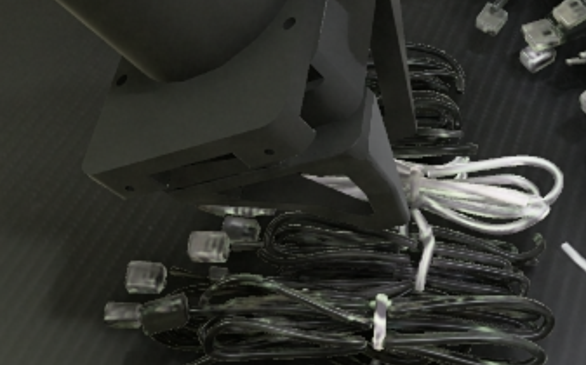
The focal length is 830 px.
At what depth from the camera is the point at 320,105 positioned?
0.701 ft

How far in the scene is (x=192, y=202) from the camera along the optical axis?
0.252 metres

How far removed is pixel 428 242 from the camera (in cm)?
28.6

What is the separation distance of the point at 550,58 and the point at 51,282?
0.220m

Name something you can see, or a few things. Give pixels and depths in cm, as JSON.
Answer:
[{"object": "white tied cable", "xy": [484, 200], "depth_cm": 29.5}]

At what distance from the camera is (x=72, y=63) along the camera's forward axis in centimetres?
39.2

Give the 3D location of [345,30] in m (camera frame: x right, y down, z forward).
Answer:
(0.014, -0.041, 0.220)

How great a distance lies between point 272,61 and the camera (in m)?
0.201

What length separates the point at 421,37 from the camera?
38.1 centimetres

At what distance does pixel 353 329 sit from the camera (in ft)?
0.879

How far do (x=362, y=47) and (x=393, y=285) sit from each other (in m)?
0.097

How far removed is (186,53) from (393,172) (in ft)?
0.253

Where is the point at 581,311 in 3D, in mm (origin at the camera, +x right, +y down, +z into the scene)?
(107, 48, 305)

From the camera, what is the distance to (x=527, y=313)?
0.880 feet
